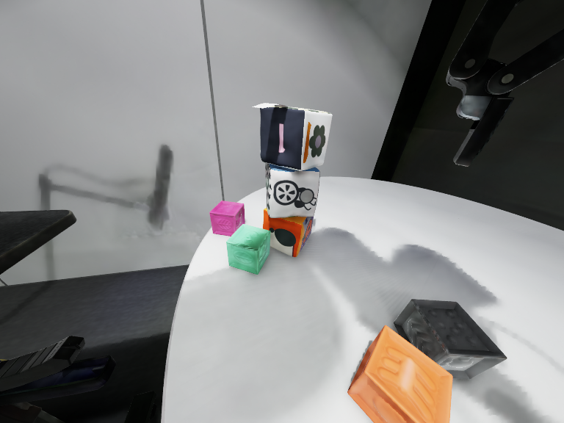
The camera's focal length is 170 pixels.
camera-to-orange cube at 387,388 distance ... 13 centimeters
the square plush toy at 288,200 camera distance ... 27 centimeters
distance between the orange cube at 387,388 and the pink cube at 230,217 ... 30 centimeters
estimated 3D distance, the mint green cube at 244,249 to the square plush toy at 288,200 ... 10 centimeters
